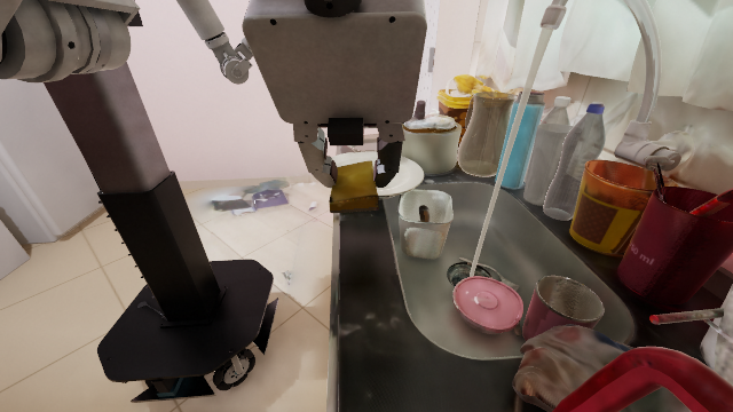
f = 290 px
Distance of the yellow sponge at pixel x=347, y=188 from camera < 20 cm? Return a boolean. False
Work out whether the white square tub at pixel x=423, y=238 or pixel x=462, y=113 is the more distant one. Pixel x=462, y=113
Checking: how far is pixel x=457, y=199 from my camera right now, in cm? 75.1 cm
